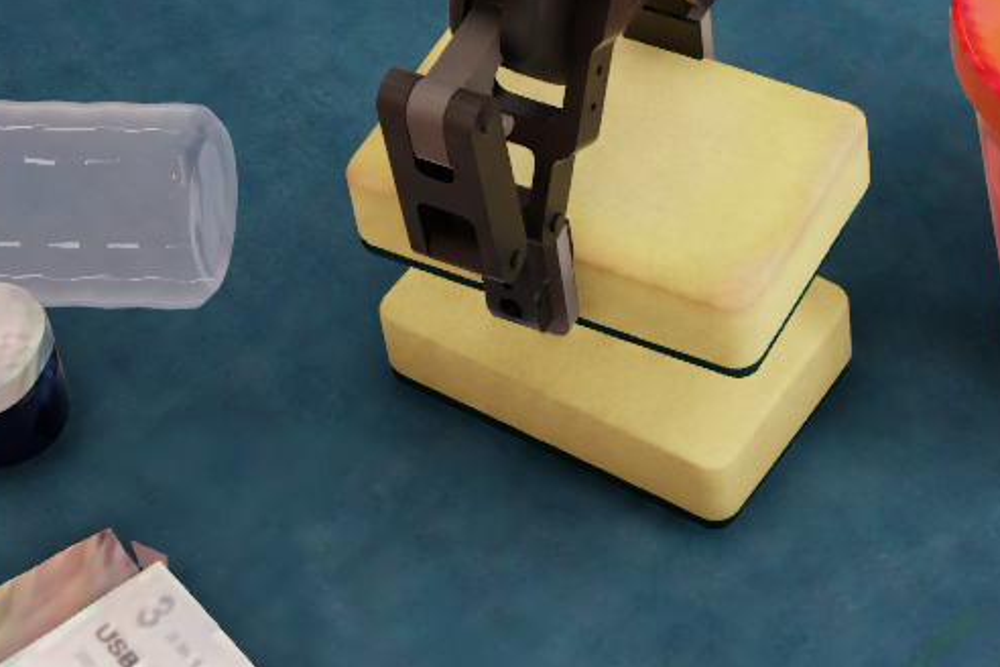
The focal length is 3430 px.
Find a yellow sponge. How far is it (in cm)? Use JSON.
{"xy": [724, 234], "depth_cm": 81.4}
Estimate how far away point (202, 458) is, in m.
0.920
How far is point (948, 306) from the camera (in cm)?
93.8
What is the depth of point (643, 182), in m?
0.828
